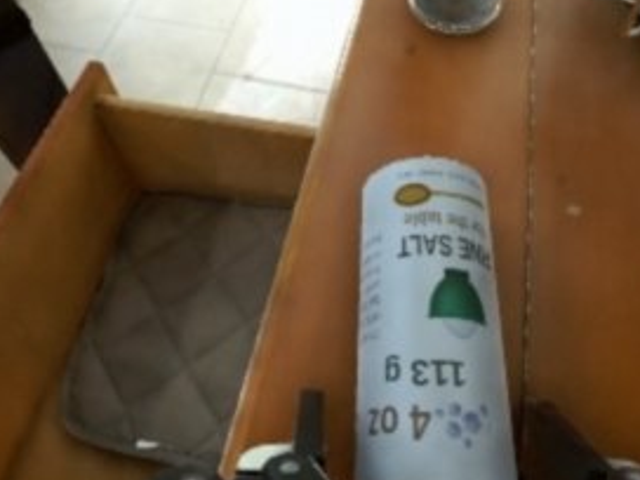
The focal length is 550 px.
Tell me how far into the scene the point at (x=474, y=441) sits, measured from the camera. Report lengths in cm. Leave out the unit.
13.0
Tell me how far into the scene the point at (x=565, y=361) sits, measured from the camera. Report lengths in cm. Leave out the unit.
17.9
Tell me how far into the scene the point at (x=427, y=403) sits, measured from the camera. Report lengths in cm. Leave out the unit.
13.3
Tell me how far into the scene the point at (x=330, y=165) sits, measured from the camera. Report lengths in cm. Leave out the unit.
21.4
Tell me how far into the scene the point at (x=170, y=118) sits, measured from the camera. Report lengths in cm. Leave out the unit.
40.1
Tell me how far into the scene the point at (x=349, y=314) sits, measured from the camera. Report lengths in cm. Leave out the unit.
18.6
How far would I have to move to get from the point at (x=427, y=403) to the point at (x=349, y=314) in a straight line? Report lengths in cm. Leave out the unit.
5.7
How far would I have to move to get from the point at (x=330, y=165) to the point at (x=474, y=441) in a straight line? Report lengths in cm. Leave out the unit.
11.7
